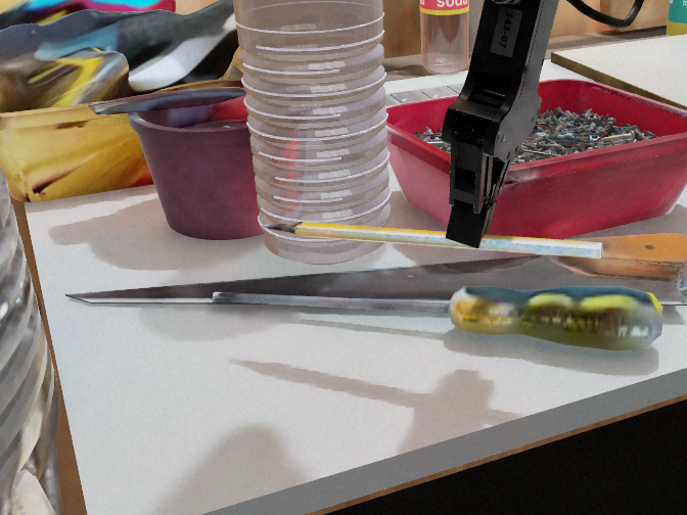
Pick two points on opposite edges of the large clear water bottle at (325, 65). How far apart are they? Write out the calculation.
Real size: about 8.4 cm
Edges: (242, 68), (382, 63)
Size in pixels = sqrt((382 - 242)^2 + (68 - 63)^2) = 140 px
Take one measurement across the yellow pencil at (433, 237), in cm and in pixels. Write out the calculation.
Real size: about 18.4 cm
Edges: (260, 225), (602, 250)
Size in pixels = sqrt((602 - 260)^2 + (250 - 225)^2) = 343 px
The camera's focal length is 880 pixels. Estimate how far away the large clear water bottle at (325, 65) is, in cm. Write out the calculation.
Distance from the camera = focal length * real size / size in pixels = 880 * 8.4 / 140 = 52.8 cm
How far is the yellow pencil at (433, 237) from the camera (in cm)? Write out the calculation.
Distance from the camera = focal length * real size / size in pixels = 880 * 18.4 / 343 = 47.2 cm
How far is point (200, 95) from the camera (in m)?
0.63
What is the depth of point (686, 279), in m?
0.54
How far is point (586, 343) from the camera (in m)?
0.47
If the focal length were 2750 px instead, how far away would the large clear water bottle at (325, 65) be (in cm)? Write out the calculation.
Distance from the camera = focal length * real size / size in pixels = 2750 * 8.4 / 140 = 165.0 cm
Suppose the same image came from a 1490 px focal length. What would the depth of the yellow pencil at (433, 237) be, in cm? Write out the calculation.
Distance from the camera = focal length * real size / size in pixels = 1490 * 18.4 / 343 = 79.9 cm
